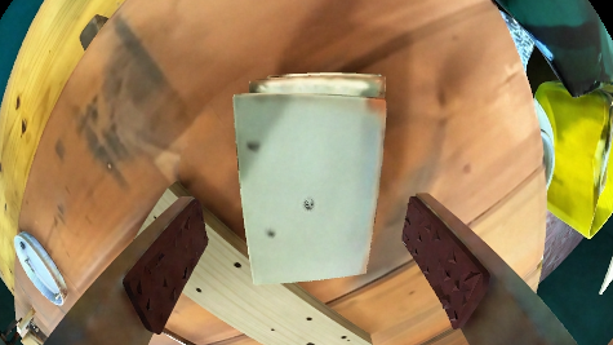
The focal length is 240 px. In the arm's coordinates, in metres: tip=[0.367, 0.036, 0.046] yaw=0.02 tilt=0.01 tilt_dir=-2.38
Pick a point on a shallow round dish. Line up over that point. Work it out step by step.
Shallow round dish: at (43, 277)
Where the gripper would land: (304, 207)
Offset right in the picture ≈ -0.323 m
Offset up in the picture ≈ -0.115 m
Picture right, in the arm's axes = (cos(yaw), sin(yaw)) = (cos(0.02), sin(0.02)) = (1.000, 0.020)
Picture up, in the arm's axes = (-sin(yaw), cos(yaw)) = (-0.020, 1.000)
Move = offset right × picture right + offset up × picture up = -0.323 × (1.000, 0.020) + (-0.115) × (-0.020, 1.000) = (-0.321, -0.121) m
Goal = tip + move = (0.367, 0.036) + (-0.321, -0.121) = (0.046, -0.085) m
Distance to move = √((-0.321)² + (-0.121)²) = 0.343 m
Already lined up (within 0.02 m)? 0.343 ≥ 0.02, so no
